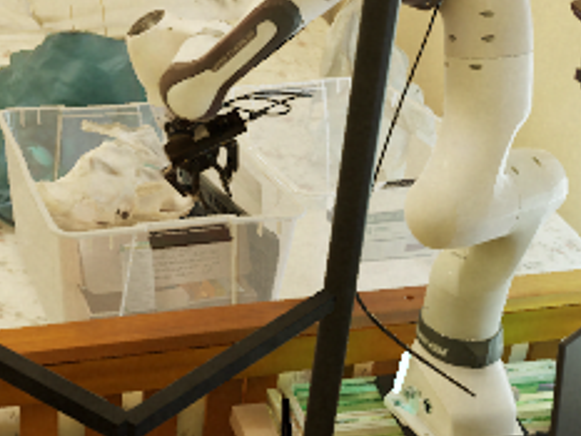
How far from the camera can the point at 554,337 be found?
6.066ft

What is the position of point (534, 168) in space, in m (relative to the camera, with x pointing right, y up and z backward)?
(0.321, 0.065, -1.501)

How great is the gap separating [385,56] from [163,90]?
0.590 meters

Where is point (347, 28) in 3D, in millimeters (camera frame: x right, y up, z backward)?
(117, 394, -2352)

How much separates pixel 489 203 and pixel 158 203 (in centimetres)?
71.4

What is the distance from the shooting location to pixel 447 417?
1533 millimetres

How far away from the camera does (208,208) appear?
6.203ft

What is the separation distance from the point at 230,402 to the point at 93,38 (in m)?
0.753

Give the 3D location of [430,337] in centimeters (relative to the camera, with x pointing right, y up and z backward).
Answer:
(19.5, -16.9, -156.7)

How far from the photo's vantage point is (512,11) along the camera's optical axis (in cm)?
140.1

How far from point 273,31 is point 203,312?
424 mm

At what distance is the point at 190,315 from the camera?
1631mm

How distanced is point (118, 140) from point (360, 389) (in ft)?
2.118

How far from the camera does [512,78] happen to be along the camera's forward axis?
55.89 inches

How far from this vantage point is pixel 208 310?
1.649 meters

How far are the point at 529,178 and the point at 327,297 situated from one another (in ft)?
1.318

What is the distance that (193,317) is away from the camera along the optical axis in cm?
162.6

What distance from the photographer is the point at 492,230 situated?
57.41 inches
